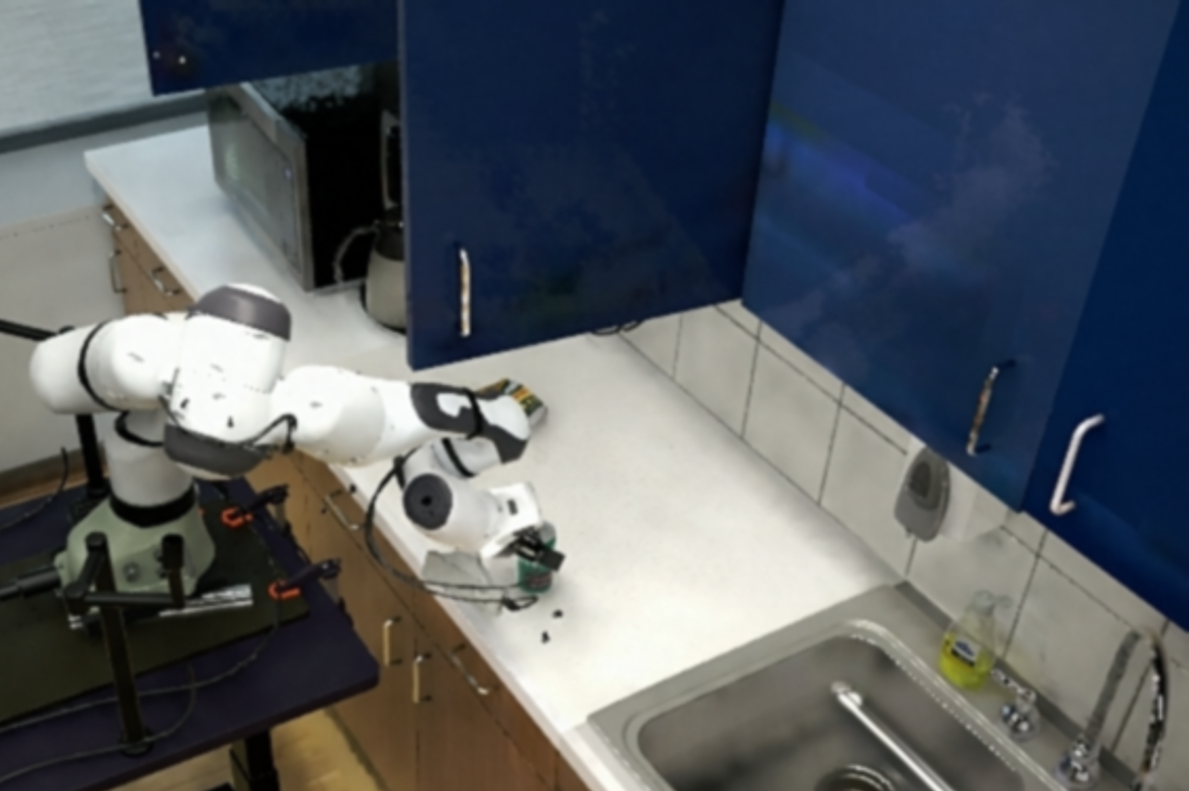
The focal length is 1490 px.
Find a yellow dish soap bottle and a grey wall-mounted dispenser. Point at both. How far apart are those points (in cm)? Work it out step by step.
Yellow dish soap bottle: pixel (971, 642), depth ~ 204.2 cm
Grey wall-mounted dispenser: pixel (920, 501), depth ~ 201.6 cm
Gap across the image ~ 20.8 cm
Depth gap = 204.2 - 201.6 = 2.6 cm
Straight-line distance = sqrt(gap across the image**2 + depth gap**2) = sqrt(20.8**2 + 2.6**2) = 21.0 cm
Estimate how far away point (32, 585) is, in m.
2.04
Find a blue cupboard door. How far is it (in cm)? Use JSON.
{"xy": [954, 167], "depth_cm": 142.7}
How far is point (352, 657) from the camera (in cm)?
207.6
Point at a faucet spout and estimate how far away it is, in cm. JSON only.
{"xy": [1160, 667], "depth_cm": 167.2}
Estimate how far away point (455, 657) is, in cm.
228.8
